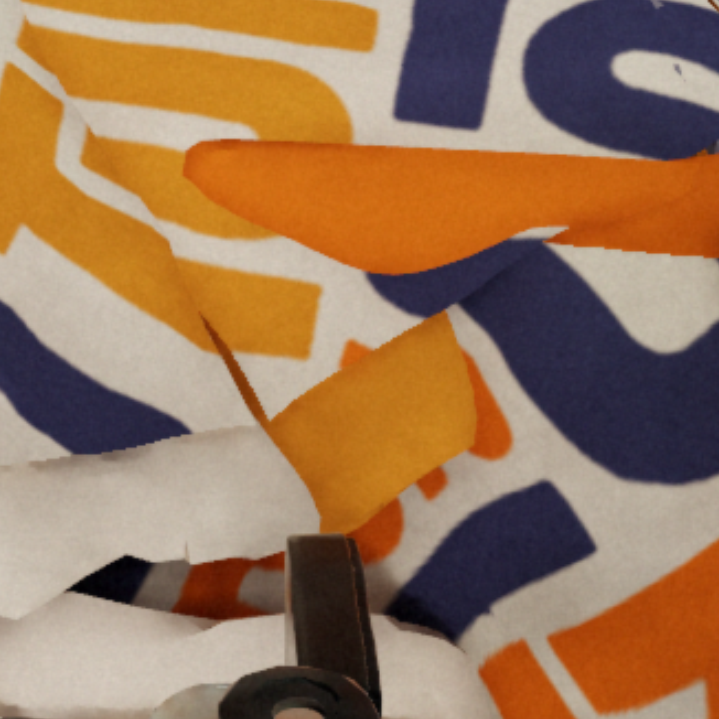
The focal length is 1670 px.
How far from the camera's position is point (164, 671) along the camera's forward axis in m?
0.182

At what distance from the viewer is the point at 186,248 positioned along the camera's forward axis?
184 millimetres

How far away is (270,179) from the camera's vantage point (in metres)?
0.185

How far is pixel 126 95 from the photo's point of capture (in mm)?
191

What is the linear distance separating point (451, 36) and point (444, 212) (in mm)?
24

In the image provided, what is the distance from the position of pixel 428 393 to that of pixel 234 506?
0.025 metres

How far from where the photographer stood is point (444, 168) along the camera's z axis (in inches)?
7.32

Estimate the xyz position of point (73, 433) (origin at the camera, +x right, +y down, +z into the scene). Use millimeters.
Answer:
(-28, 7, 165)

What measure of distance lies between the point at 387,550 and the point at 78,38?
0.069m

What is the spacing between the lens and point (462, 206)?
18.6 centimetres

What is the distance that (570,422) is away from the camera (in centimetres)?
17.7

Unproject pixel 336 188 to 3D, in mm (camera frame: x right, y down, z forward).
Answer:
(-3, -19, 185)

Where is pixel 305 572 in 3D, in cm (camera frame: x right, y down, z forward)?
(-0.5, 2.0, 15.4)

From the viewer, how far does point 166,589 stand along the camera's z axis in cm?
18.6

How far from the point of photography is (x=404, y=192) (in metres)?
0.185
